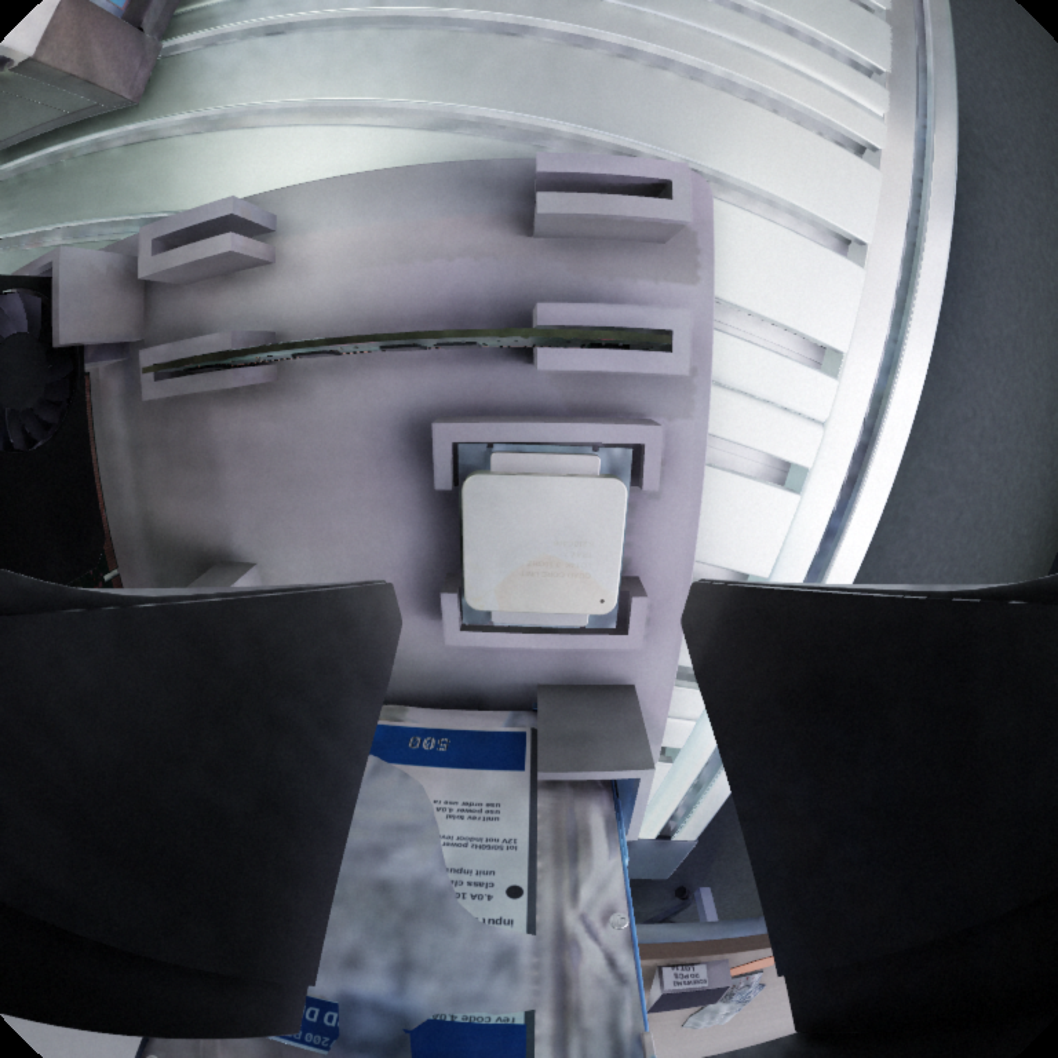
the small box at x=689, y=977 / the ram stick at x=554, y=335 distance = 67.4 centimeters.
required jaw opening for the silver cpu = 4.3 centimeters.
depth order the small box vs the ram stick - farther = The small box.
